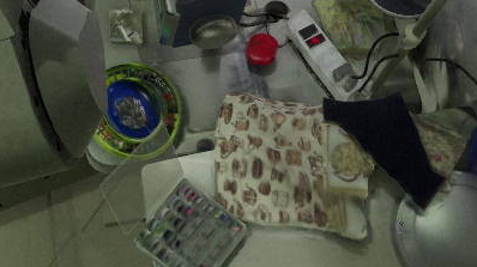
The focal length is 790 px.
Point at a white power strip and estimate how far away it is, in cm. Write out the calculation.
Location: (331, 61)
Endpoints: (314, 70), (337, 51)
Size in pixels = sqrt((337 - 314)^2 + (70 - 51)^2) = 30 px
Actual size ≈ 4.8 cm
Depth = focal length * actual size / size in pixels = 790 * 4.8 / 30 = 126.4 cm
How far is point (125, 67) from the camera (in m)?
1.26
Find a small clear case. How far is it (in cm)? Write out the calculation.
Location: (126, 18)
Endpoints: (110, 27), (142, 27)
Size in pixels = 142 - 110 = 32 px
Actual size ≈ 5.2 cm
Depth = focal length * actual size / size in pixels = 790 * 5.2 / 32 = 128.4 cm
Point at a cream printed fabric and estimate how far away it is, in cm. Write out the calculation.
Location: (336, 186)
Endpoints: (339, 234), (348, 133)
Size in pixels = sqrt((348 - 339)^2 + (234 - 133)^2) = 101 px
Actual size ≈ 15.0 cm
Depth = focal length * actual size / size in pixels = 790 * 15.0 / 101 = 117.3 cm
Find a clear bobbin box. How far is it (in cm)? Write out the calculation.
Location: (192, 240)
Endpoints: (157, 209), (224, 262)
Size in pixels = sqrt((224 - 157)^2 + (262 - 209)^2) = 85 px
Actual size ≈ 11.7 cm
Depth = focal length * actual size / size in pixels = 790 * 11.7 / 85 = 108.7 cm
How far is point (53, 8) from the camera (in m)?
0.54
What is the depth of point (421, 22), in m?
1.07
